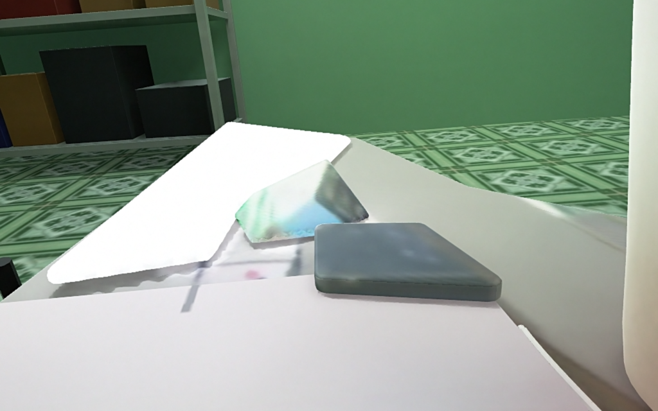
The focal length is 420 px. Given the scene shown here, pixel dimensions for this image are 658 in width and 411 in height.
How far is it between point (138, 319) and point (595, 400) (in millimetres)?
230

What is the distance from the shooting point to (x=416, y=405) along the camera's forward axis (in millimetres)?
169

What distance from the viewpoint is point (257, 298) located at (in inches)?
9.84

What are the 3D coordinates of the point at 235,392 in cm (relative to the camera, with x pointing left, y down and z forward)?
(4.0, 8.1, 18.3)

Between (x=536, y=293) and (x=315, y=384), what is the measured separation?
154mm

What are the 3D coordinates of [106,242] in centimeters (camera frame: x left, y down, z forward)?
(17.8, 3.0, 33.9)

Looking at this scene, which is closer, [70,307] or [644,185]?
[644,185]

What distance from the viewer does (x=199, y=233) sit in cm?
34.5

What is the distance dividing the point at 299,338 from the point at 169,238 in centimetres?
17.7

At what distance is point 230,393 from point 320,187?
0.858 ft

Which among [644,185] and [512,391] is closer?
[644,185]

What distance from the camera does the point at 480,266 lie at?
0.802 feet

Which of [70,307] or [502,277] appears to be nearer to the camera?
[70,307]

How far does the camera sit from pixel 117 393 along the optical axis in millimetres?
186

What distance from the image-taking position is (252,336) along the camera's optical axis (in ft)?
0.713

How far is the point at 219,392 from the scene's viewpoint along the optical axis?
0.183 m

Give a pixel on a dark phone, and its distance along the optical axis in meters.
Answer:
(372, 261), 0.259 meters

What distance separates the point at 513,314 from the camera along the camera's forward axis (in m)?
0.241
